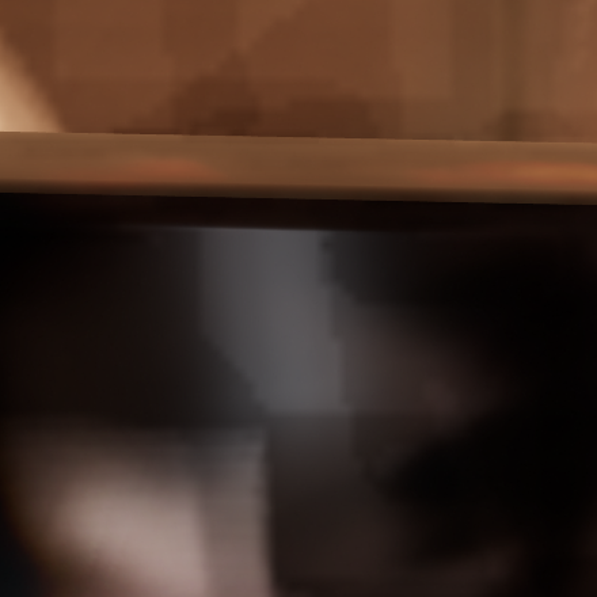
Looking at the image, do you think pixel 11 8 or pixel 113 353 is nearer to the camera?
pixel 113 353

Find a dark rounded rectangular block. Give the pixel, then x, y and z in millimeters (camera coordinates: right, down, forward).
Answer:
(229, 537), at (-7, 23, 81)

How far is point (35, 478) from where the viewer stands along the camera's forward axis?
0.255 feet

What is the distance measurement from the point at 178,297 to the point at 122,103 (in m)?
0.078

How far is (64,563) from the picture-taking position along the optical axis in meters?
0.083

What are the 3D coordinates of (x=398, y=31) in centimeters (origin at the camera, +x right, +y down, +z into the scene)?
(1.5, -4.0, 13.2)

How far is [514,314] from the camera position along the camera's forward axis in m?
0.067

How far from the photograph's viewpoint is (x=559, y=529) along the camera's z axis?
0.079 m

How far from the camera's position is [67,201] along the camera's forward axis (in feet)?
0.211

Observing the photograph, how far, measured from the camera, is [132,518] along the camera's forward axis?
3.14 inches

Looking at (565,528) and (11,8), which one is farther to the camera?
(11,8)

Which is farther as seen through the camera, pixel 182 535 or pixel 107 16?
pixel 107 16

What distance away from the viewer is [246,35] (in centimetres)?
13.2

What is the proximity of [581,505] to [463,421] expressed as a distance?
0.61 inches

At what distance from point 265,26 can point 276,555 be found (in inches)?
3.26

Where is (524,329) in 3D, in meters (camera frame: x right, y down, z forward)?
(0.018, 0.002, 0.068)

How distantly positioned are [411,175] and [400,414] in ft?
0.067

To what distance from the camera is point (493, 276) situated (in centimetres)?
6.5
